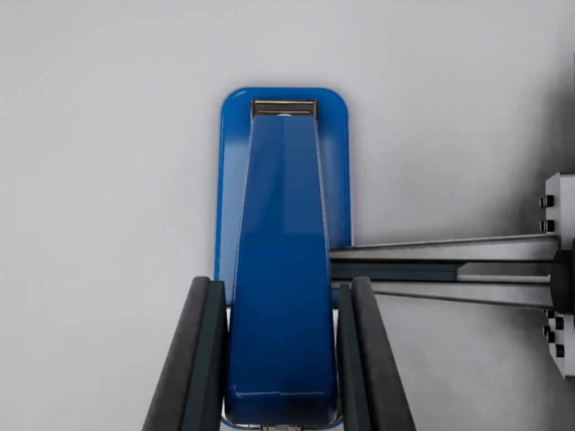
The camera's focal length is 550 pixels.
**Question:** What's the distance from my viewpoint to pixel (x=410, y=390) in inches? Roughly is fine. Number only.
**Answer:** 9

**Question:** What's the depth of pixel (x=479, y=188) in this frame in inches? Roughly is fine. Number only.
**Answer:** 9

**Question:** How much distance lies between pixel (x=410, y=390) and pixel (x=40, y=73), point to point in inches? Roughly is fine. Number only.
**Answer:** 8

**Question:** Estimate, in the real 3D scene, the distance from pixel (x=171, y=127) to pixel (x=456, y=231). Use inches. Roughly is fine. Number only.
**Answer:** 5

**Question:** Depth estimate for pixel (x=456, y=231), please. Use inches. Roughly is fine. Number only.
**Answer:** 9

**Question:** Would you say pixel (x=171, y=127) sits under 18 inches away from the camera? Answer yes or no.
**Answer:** yes

